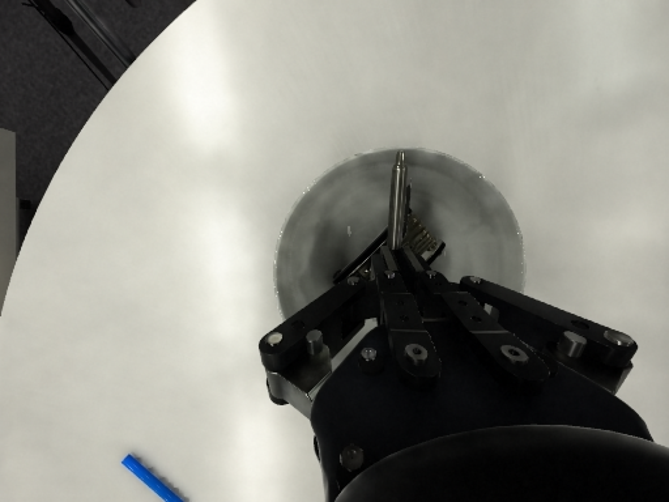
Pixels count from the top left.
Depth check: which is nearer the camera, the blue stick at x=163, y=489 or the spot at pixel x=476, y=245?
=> The spot at pixel x=476, y=245.
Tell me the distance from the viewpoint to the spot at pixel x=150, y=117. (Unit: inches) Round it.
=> 9in.
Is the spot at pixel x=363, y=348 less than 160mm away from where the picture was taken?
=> Yes.
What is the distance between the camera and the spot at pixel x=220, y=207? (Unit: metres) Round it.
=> 0.23m.
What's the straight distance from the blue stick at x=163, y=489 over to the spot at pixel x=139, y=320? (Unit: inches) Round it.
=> 7in.
